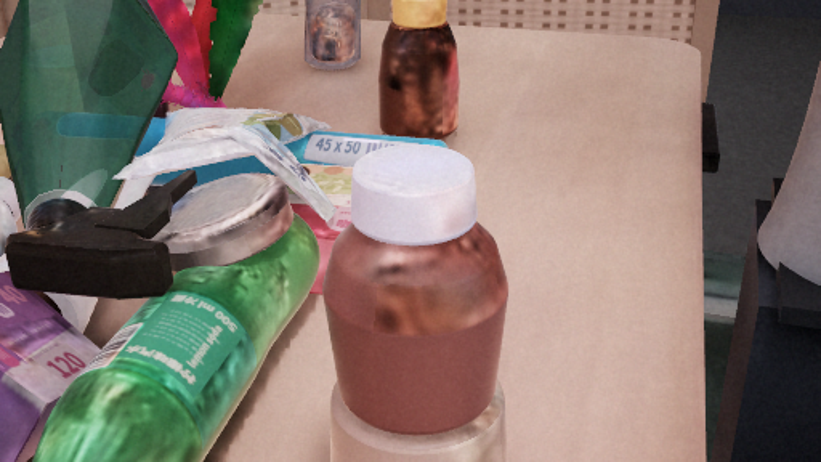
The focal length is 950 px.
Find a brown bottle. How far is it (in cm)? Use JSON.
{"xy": [424, 100], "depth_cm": 69.4}
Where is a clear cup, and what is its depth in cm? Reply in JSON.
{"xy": [321, 40], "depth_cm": 86.6}
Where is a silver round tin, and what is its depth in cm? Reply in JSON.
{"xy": [223, 257], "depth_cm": 42.9}
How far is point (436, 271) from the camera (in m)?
0.297
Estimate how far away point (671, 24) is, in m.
1.378
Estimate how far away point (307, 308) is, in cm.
50.8
